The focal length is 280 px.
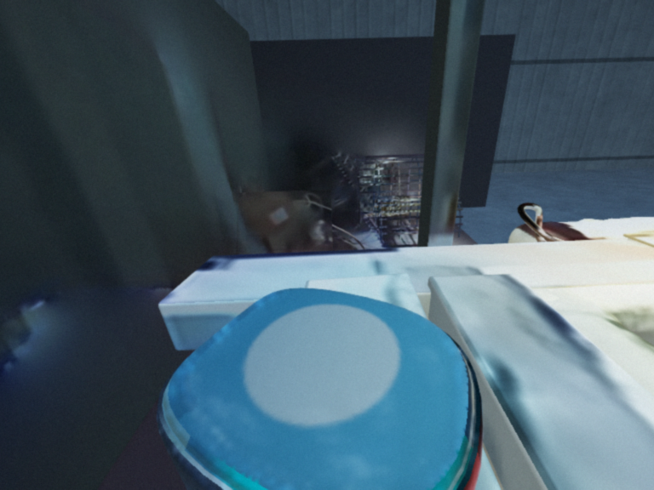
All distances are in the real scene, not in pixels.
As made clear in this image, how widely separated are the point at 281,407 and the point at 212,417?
15 mm

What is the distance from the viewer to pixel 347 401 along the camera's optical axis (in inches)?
2.50

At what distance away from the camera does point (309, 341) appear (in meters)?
0.08

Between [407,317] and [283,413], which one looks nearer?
[283,413]

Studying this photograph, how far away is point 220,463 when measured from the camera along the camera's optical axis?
0.06m

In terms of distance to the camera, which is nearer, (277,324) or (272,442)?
(272,442)

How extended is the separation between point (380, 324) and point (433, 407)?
2.9cm

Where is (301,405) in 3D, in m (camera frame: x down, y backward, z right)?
(0.038, -0.064, -0.006)

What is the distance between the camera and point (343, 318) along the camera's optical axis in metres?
0.09

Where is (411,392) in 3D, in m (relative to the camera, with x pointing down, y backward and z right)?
(0.036, -0.064, 0.020)

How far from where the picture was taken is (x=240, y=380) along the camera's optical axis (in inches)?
2.84

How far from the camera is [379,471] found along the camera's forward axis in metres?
0.05

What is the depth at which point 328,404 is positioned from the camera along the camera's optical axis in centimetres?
6.3

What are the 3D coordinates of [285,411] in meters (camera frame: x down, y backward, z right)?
(0.038, -0.063, -0.009)

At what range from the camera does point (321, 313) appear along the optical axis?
94 millimetres

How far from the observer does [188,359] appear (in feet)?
0.27

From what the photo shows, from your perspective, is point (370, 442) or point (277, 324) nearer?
point (370, 442)

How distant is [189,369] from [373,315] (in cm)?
5.5

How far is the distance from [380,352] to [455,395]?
0.02 metres

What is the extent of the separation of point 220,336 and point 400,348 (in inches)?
2.18
